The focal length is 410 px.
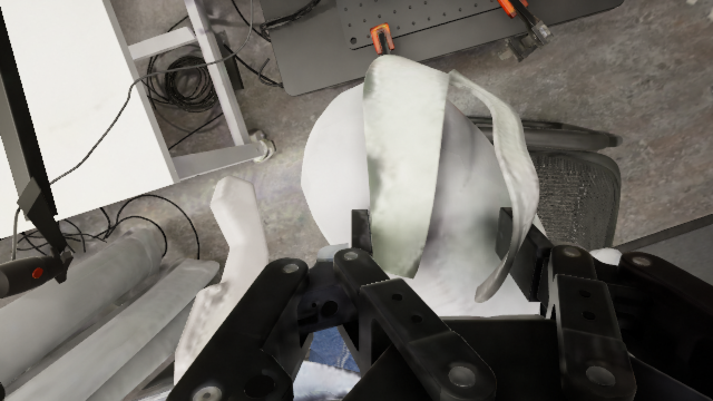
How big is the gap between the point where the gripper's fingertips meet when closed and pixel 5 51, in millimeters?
512

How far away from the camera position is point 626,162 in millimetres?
1396

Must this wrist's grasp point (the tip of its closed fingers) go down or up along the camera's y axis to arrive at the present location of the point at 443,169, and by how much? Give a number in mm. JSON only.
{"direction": "up", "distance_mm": 24}

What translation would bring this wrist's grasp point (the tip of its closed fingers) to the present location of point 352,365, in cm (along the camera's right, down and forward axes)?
(-3.7, 20.9, 36.6)

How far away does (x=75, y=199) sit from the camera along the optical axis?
802 mm

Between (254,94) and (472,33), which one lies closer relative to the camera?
(472,33)

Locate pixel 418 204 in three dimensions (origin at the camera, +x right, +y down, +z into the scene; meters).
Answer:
(0.024, 0.002, 0.159)

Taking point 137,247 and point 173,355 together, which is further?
point 173,355

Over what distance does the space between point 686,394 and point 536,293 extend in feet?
0.202

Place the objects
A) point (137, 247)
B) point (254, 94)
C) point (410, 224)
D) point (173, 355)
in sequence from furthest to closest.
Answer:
1. point (173, 355)
2. point (254, 94)
3. point (137, 247)
4. point (410, 224)

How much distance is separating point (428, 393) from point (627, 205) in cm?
163.7

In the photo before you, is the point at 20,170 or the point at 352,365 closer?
the point at 20,170

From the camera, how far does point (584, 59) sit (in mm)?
1343

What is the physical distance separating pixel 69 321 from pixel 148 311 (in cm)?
17.8

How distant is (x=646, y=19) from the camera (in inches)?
51.32

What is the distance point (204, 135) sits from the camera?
1510mm

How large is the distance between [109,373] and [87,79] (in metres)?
0.634

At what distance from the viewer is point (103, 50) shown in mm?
738

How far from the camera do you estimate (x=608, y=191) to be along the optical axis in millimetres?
1002

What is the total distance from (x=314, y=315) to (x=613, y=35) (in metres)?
1.572

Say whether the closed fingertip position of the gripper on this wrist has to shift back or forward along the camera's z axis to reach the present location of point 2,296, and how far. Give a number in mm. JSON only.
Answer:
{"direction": "forward", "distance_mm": 236}

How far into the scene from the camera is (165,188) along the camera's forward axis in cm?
156.6

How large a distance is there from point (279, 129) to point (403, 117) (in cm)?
136.6

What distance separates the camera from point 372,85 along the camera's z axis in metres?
0.177

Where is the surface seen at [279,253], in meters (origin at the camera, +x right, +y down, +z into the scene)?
(-0.299, 0.204, 1.577)

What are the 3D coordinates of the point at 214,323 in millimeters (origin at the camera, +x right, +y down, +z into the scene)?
(-68, 59, 197)

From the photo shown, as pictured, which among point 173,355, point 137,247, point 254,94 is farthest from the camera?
point 173,355
